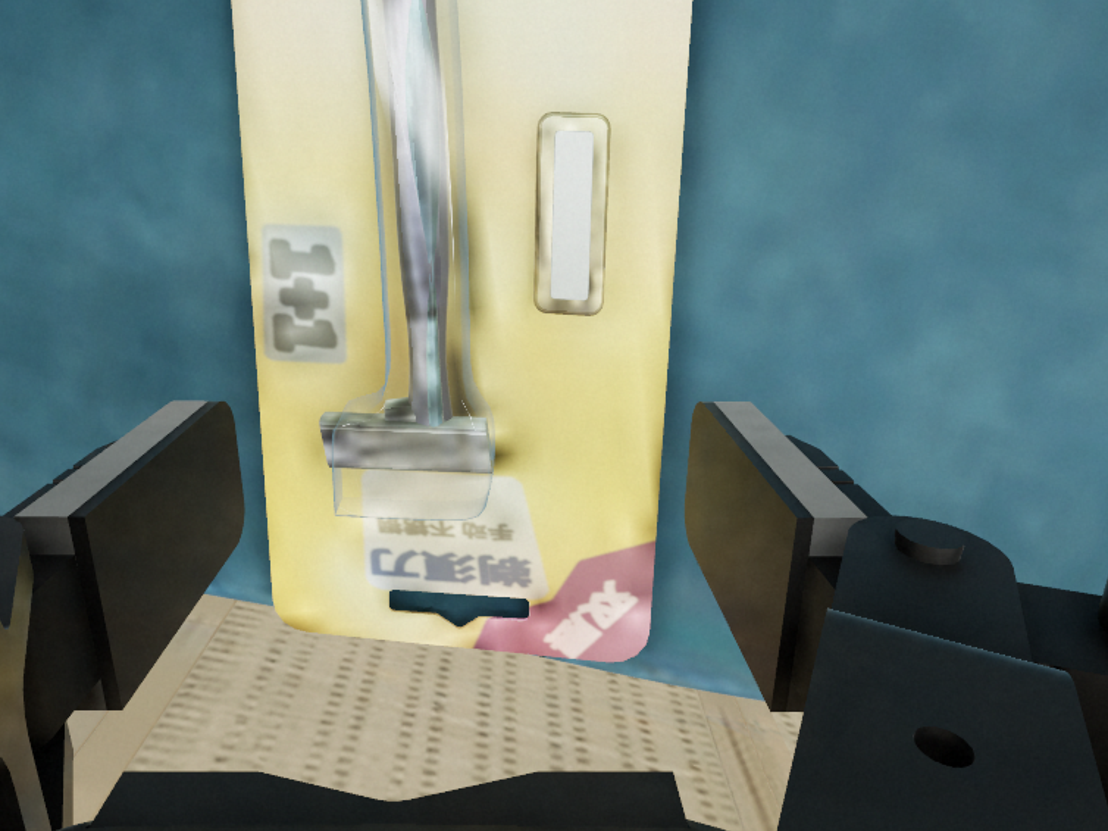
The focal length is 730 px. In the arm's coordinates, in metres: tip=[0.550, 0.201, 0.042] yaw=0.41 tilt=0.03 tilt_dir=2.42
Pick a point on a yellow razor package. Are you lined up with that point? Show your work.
Yellow razor package: at (497, 8)
Spot straight below the gripper: (481, 357)
Gap right in the image ≈ 0.004 m
Gap up in the image ≈ 0.072 m
Image right, in the arm's axes = (cos(yaw), sin(yaw)) = (cos(0.41), sin(0.41)) = (0.917, 0.399)
Image up, in the arm's axes = (-sin(yaw), cos(yaw)) = (-0.399, 0.917)
Move = gap right × image right + gap up × image up = 0.004 × (0.917, 0.399) + 0.072 × (-0.399, 0.917) = (-0.025, 0.068) m
Goal = tip + move = (0.550, 0.201) + (-0.025, 0.068) = (0.525, 0.269) m
Length of the move = √((-0.025)² + 0.068²) = 0.072 m
Lined up (within 0.02 m)? 0.072 ≥ 0.02, so no
